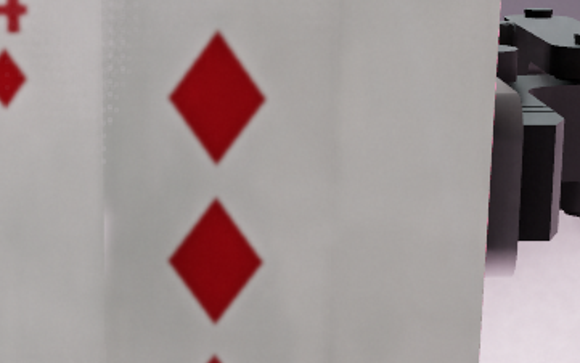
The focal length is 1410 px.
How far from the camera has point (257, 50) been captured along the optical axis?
14.3 cm

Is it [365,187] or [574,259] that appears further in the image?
[574,259]

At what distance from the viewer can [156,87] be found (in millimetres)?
144

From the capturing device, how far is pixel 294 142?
145mm

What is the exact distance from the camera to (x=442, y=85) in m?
0.142

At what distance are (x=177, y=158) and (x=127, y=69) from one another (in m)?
0.010

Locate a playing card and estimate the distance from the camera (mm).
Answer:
[230, 111], 145 mm

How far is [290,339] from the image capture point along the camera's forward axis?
15.0 cm

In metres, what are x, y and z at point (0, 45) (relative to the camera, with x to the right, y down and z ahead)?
(-0.029, -0.014, 0.140)

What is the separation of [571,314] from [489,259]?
241 mm

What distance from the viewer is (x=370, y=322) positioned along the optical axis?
0.489ft

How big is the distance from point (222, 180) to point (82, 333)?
0.022 meters

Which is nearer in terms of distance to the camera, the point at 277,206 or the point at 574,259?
the point at 277,206

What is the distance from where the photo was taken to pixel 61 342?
14.9cm

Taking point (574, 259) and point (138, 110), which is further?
point (574, 259)

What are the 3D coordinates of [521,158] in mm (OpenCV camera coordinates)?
(26, -3, 161)

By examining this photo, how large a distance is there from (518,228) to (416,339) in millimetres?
22

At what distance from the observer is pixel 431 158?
14.4 centimetres
